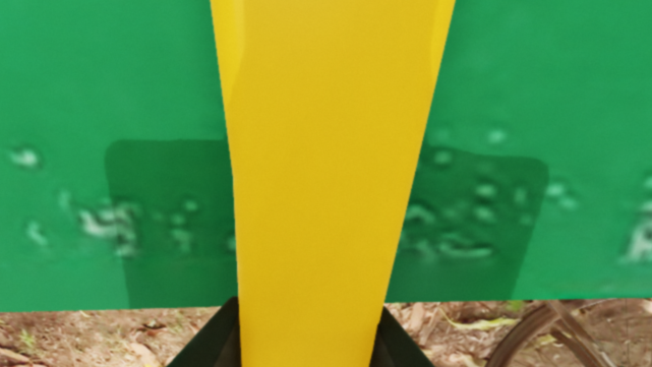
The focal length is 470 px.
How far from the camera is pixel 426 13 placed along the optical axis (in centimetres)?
6.2

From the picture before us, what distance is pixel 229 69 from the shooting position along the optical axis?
2.56 inches

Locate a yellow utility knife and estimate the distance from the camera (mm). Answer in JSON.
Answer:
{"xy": [348, 103], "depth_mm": 68}

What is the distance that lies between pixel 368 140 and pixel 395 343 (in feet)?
0.125

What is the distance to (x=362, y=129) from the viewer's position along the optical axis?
70 millimetres

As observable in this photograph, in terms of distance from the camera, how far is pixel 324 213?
0.077 metres

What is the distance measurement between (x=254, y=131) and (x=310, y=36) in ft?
0.053

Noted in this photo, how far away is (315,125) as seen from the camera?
0.228ft

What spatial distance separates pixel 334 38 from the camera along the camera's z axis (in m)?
0.063

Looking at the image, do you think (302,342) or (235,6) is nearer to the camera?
(235,6)

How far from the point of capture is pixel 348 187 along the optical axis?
0.246ft

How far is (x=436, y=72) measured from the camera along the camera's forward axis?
2.67 inches

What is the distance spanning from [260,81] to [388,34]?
1.9 cm

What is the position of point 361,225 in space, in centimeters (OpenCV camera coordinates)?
(0.6, 0.7, 7.9)

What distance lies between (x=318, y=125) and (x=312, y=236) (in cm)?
2.0

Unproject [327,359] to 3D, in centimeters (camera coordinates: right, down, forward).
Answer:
(0.0, 3.6, 9.5)

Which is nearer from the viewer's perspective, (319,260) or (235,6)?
(235,6)
